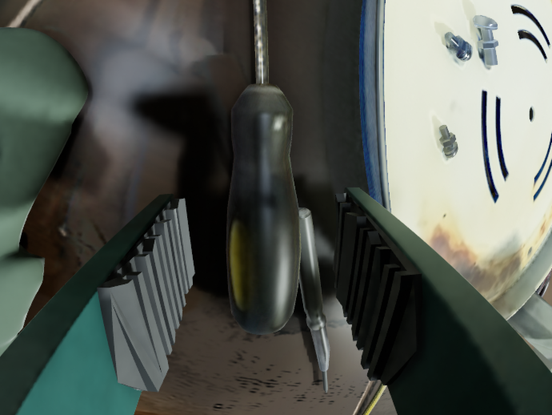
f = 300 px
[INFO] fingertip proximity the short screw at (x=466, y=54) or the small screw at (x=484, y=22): The short screw
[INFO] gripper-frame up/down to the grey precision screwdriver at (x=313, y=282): Down 0.04 metres
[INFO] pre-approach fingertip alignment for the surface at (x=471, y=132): Right 0.10 metres and up 0.03 metres
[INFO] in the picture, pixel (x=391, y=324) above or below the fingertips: Below
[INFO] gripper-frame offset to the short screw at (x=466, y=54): Right 0.08 metres, up 0.06 metres and forward 0.03 metres
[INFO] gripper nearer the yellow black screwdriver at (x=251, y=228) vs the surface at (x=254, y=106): The yellow black screwdriver at (x=251, y=228)
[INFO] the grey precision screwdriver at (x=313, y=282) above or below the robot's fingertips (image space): Below
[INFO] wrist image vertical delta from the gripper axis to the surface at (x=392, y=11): Up 0.07 metres
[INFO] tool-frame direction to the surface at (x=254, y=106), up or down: Up
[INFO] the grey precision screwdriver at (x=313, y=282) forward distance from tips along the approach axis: 0.03 metres
